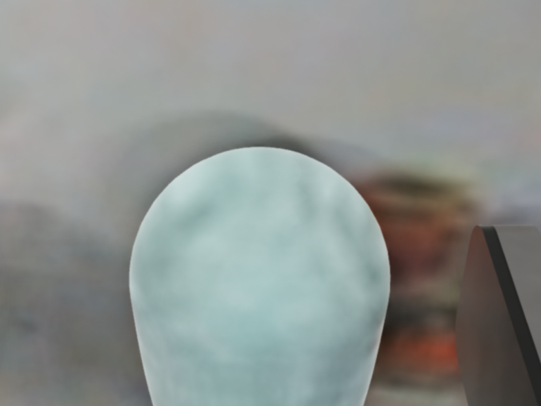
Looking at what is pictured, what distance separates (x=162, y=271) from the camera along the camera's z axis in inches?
3.78

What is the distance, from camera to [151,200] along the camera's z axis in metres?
0.120

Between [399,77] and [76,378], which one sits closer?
[399,77]

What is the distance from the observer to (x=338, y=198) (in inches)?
3.88

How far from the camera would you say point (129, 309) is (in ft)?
0.433

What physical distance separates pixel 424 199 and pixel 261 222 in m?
0.034

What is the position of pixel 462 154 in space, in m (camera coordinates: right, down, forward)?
(0.025, -0.006, 0.116)

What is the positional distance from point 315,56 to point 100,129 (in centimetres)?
2.8

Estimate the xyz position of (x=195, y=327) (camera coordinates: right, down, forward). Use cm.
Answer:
(-0.8, 1.3, 9.4)

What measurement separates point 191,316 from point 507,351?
3.4 centimetres

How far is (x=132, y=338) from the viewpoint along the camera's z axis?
5.33 inches

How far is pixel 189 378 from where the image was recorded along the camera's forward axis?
0.098 m

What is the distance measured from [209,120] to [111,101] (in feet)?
0.040

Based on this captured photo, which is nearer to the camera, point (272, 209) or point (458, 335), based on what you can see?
point (272, 209)

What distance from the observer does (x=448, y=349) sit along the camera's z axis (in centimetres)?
13.7

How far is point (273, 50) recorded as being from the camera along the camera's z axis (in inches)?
4.23

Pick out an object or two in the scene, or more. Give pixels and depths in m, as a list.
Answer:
- light blue toy hammer [228,265]: 0.092 m

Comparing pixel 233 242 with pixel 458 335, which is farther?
pixel 458 335
